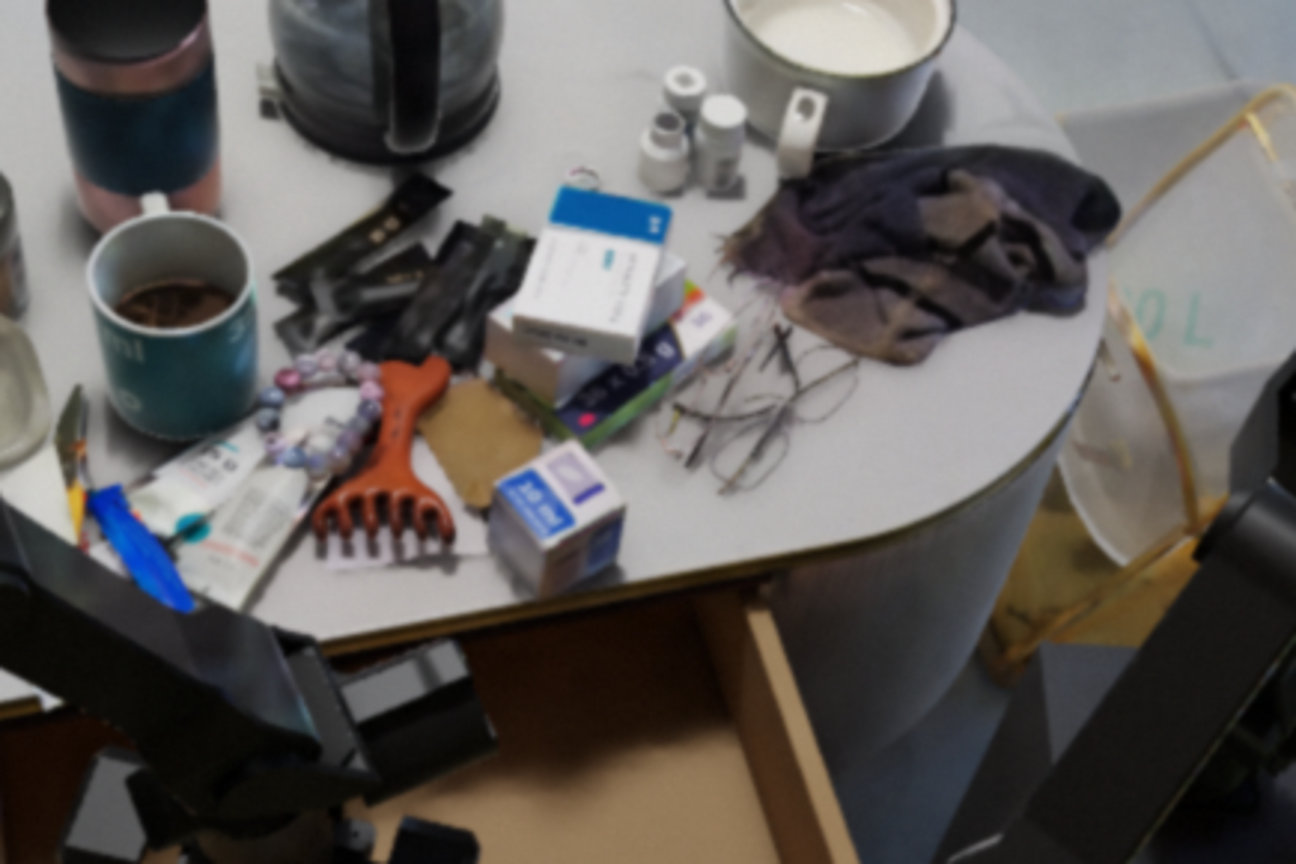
How far should the jaws open to grab the teal mug? I need it in centimetres. Just the number.
=> 7.8
Camera-to-cylindrical container at <150, 162> range? I need it in centimetres. Just the number.
=> 111.5
Along its longest axis, how long is the teal mug? I need it in centimetres. Just the number.
=> 11.9
Is the crumpled dark scarf farther from the camera than the teal mug, or is it the other way around?
=> crumpled dark scarf
how far is it the crumpled dark scarf at <859, 242> to the cylindrical container at <150, 162>
I need it in centimetres. Just the number.
=> 40.2
